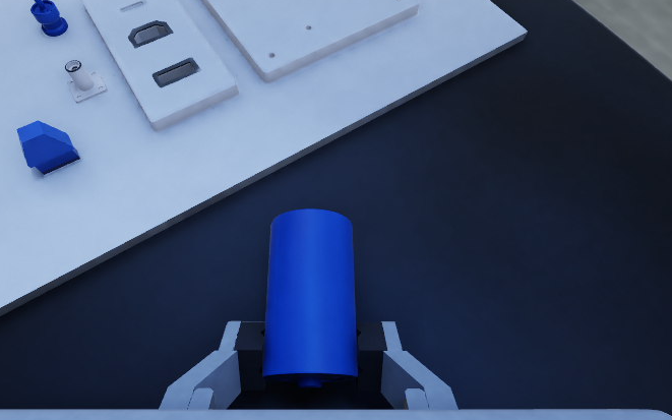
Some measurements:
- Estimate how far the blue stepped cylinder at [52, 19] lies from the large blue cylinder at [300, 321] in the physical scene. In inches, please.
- About 9.3 inches.
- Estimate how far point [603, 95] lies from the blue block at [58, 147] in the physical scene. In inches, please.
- About 11.6 inches.
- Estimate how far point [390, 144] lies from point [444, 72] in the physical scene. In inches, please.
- About 2.3 inches.
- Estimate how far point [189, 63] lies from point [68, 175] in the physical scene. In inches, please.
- About 3.4 inches.
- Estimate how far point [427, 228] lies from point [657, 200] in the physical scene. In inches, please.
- About 4.7 inches.
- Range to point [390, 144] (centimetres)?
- About 23.0 centimetres.
